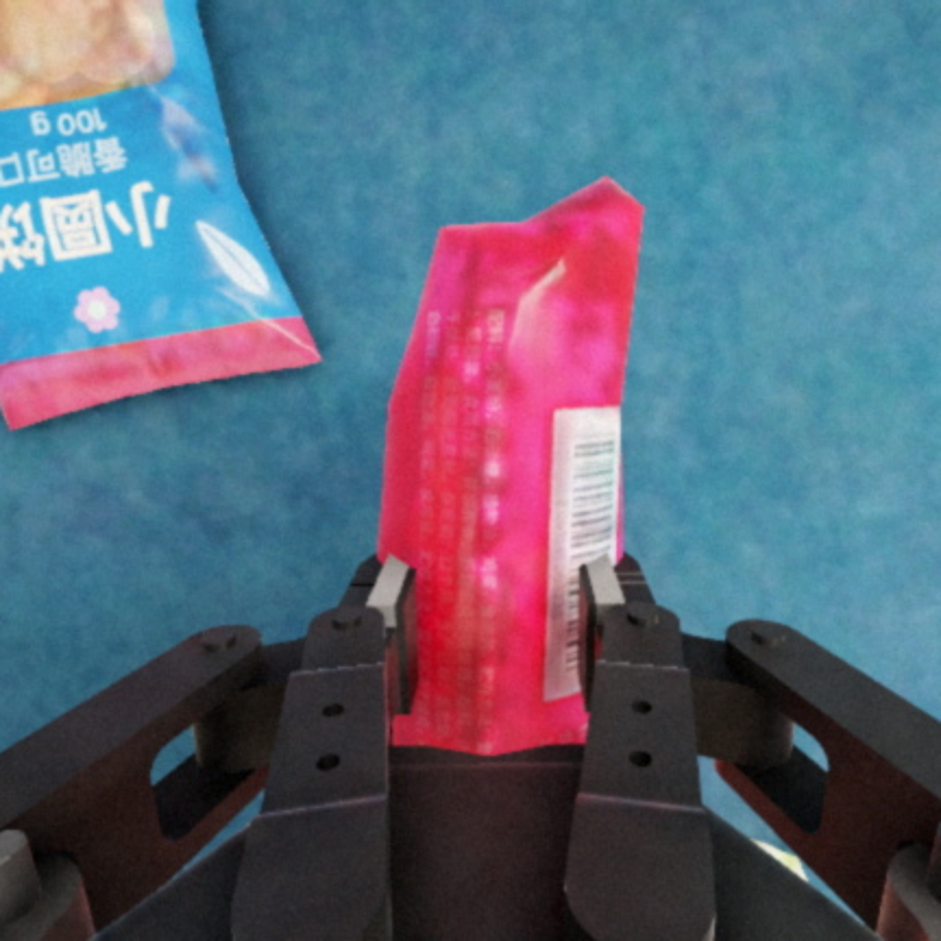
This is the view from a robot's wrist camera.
How far ahead of your fingertips is the blue biscuit bag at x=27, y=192, counting only the way the gripper faces? about 0.106 metres
What is the lateral distance, with direction, from the gripper tips to the blue biscuit bag? left: 0.155 metres
Check the wrist cam and decide if the hand goes up or down to aim at the blue biscuit bag. up
